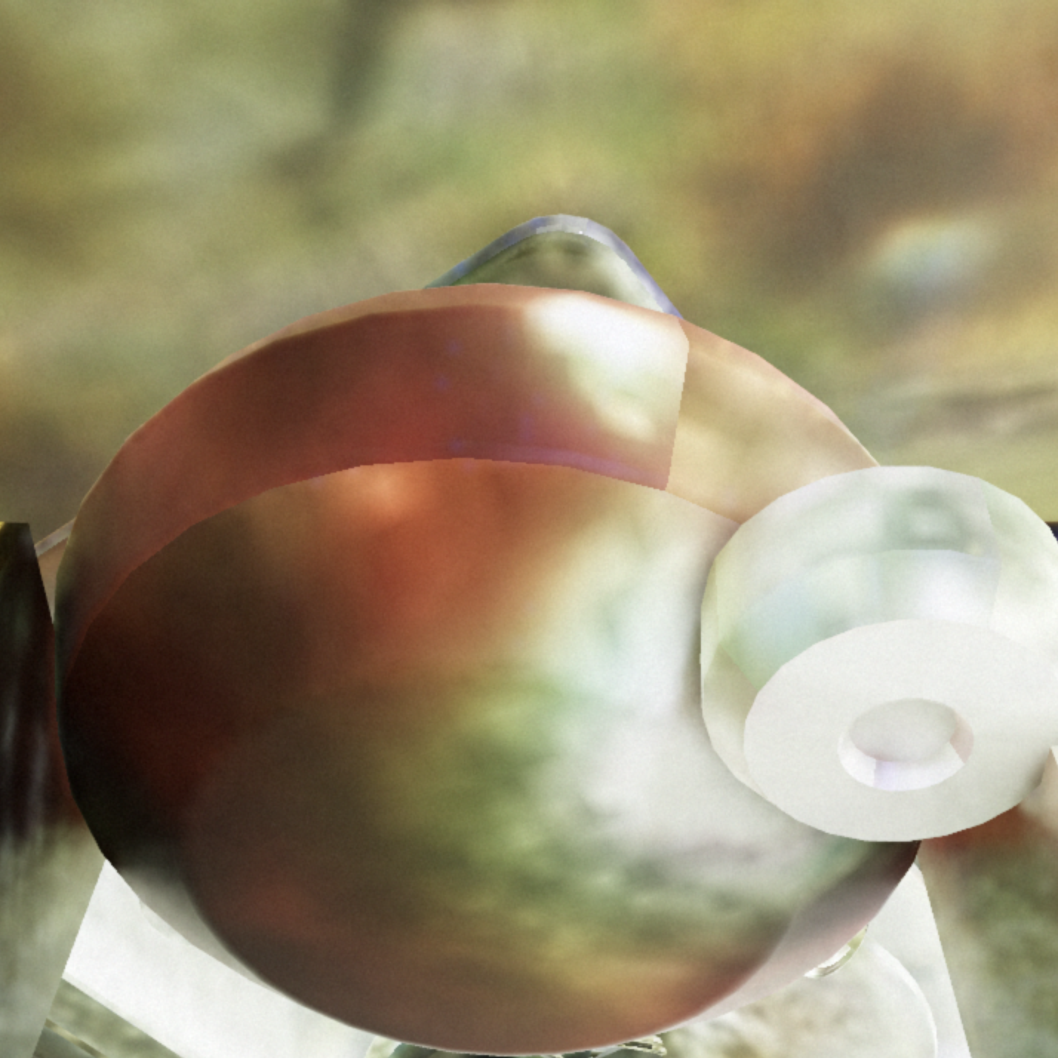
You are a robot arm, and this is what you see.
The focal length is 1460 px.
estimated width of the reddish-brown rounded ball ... 0.04 metres
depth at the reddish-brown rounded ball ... 0.06 metres
